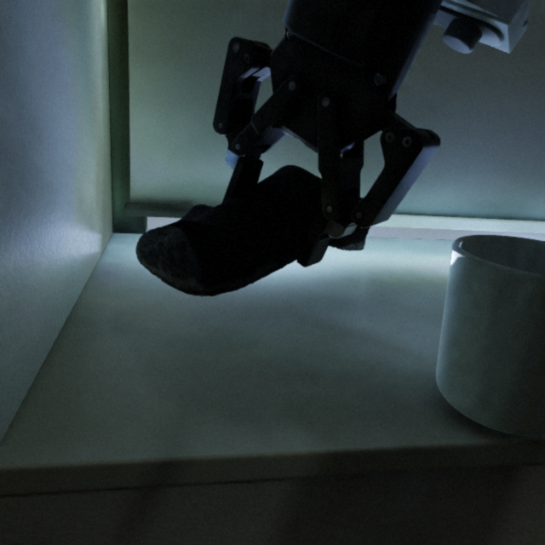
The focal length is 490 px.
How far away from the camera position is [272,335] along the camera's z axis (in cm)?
38.2

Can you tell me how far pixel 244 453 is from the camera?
0.819 feet

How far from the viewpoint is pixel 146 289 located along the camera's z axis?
0.452 metres

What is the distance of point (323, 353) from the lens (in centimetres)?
36.0

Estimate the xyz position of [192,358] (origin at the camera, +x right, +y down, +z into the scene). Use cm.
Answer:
(-5.5, 6.0, 33.7)

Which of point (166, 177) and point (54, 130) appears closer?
point (54, 130)

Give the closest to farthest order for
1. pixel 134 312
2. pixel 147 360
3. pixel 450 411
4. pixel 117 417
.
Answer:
1. pixel 117 417
2. pixel 450 411
3. pixel 147 360
4. pixel 134 312

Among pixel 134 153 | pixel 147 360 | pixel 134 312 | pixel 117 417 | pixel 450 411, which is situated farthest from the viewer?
pixel 134 153

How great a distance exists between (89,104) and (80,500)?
0.352 meters

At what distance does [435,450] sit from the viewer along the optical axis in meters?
0.269

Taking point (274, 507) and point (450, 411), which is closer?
point (274, 507)

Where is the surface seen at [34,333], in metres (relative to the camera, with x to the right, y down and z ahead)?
(-0.145, 0.037, 0.297)

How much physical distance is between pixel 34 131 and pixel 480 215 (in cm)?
54.8

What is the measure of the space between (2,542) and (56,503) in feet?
0.119

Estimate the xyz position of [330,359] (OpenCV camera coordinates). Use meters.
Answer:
(0.042, 0.063, 0.352)

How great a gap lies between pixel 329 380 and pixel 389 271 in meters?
0.274

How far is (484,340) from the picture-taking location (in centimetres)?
26.3

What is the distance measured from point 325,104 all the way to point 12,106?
16.3 cm

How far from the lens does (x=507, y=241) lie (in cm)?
31.9

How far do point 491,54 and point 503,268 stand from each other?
1.457 ft

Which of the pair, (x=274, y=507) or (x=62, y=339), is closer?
(x=274, y=507)

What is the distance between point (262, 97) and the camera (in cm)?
55.0

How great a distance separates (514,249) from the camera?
320mm
